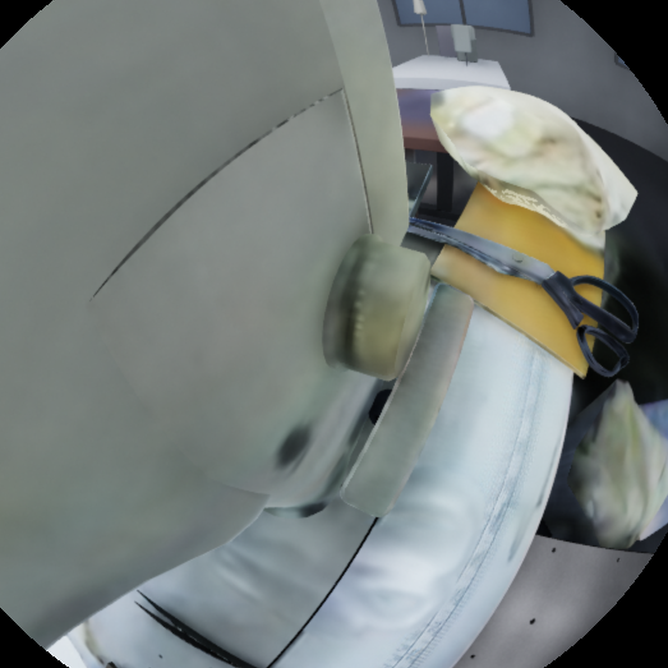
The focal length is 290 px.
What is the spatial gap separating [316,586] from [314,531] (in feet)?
0.130

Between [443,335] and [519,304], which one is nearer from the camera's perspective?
[443,335]

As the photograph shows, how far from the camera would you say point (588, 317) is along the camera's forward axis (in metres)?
0.177

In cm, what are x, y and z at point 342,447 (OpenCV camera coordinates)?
(0.6, 6.3, 15.1)

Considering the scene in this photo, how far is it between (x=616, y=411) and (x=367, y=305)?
90.1 cm

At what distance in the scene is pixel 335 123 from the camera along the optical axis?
2.18 inches

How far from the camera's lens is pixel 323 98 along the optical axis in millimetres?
49

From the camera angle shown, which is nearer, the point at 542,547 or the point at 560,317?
the point at 560,317

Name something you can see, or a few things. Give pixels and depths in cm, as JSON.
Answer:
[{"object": "dark tweezers", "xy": [183, 625], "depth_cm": 11.0}, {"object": "yellow-orange board", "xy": [506, 305], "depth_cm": 20.0}, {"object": "large scissors", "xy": [482, 248], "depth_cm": 22.5}, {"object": "sewing machine lever", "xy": [420, 390], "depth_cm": 11.6}, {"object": "sewing machine knob", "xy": [358, 314], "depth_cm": 7.9}]

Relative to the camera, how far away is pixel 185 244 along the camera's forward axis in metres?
0.035

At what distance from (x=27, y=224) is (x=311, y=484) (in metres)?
0.142

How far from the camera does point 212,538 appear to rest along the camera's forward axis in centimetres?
6.8

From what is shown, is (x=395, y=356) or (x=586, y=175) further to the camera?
(x=586, y=175)

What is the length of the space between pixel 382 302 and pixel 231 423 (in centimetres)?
4.9

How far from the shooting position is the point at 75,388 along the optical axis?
0.086 feet

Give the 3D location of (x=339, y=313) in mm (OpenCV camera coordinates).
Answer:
(1, -6, 81)

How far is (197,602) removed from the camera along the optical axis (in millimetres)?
125

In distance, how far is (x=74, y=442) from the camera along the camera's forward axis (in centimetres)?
2.7
